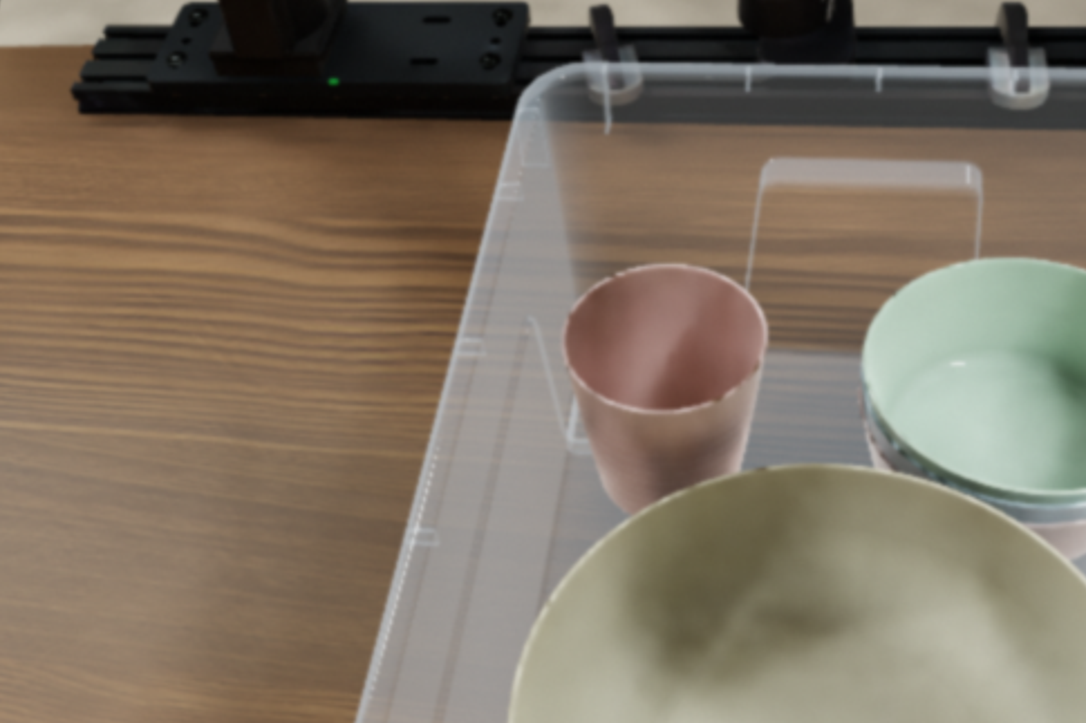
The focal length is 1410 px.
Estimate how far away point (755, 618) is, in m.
0.517
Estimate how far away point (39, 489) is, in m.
0.631
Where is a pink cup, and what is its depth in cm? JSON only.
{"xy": [668, 332], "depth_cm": 56.9}
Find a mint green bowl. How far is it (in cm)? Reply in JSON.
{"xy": [1037, 343], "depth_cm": 57.5}
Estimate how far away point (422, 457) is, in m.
0.621
